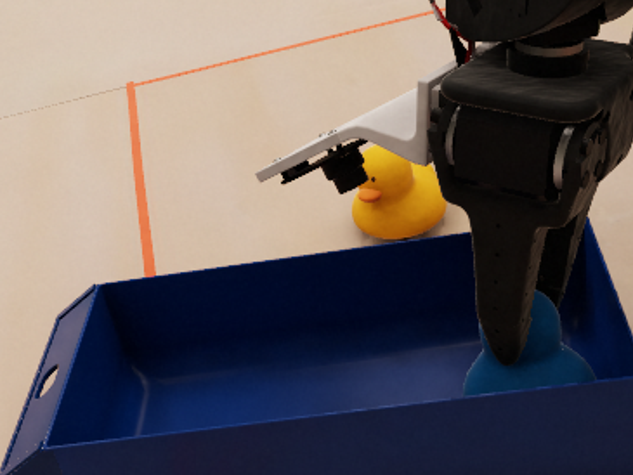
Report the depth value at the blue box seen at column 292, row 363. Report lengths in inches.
17.9
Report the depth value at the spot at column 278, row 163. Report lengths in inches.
15.1
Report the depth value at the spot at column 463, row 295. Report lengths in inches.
17.5
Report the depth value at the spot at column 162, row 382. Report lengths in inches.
18.1
